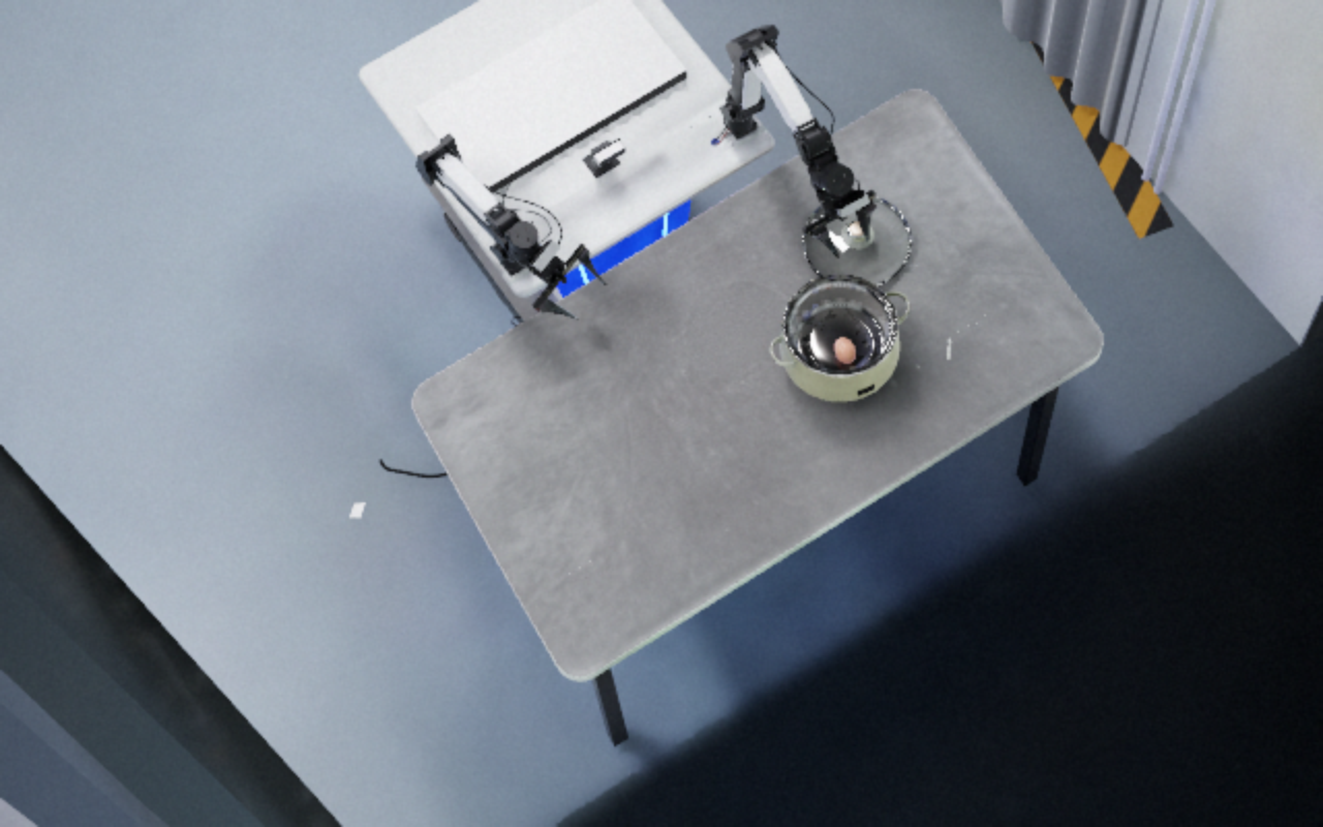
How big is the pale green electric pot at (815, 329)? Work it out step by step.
True size ≈ 26.6 cm
Opposite edges: (818, 396), (861, 278)
Size in pixels = √((861 − 818)² + (396 − 278)²) = 126 px
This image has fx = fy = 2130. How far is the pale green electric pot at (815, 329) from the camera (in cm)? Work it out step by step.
Distance = focal length × true size / size in pixels = 2130 × 26.6 / 126 = 449.7 cm
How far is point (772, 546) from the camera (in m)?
4.35
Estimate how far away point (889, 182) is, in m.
4.70
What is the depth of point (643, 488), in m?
4.42
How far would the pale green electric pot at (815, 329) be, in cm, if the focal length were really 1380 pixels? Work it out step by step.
Distance = focal length × true size / size in pixels = 1380 × 26.6 / 126 = 291.3 cm
